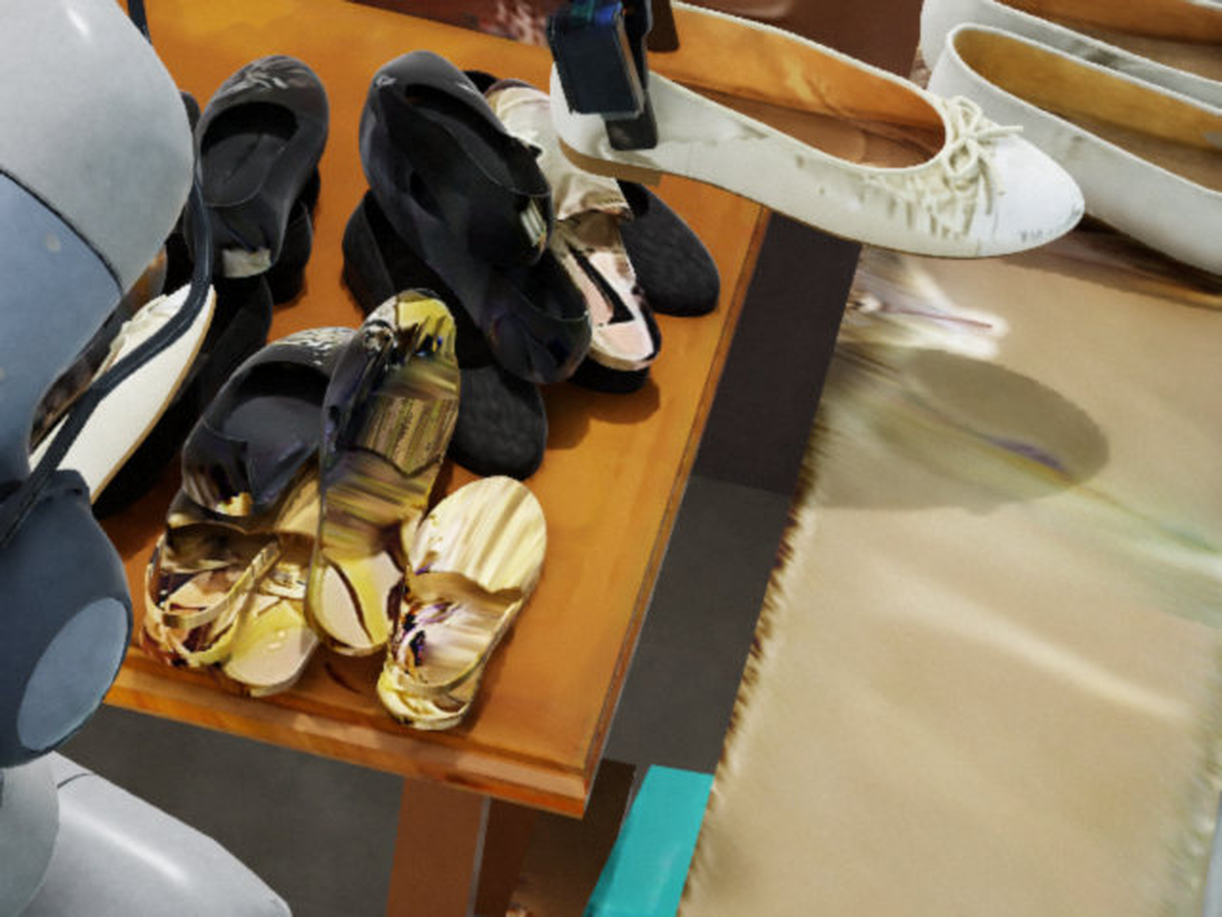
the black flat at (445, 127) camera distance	3.0 metres
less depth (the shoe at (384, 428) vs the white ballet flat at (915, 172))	the white ballet flat
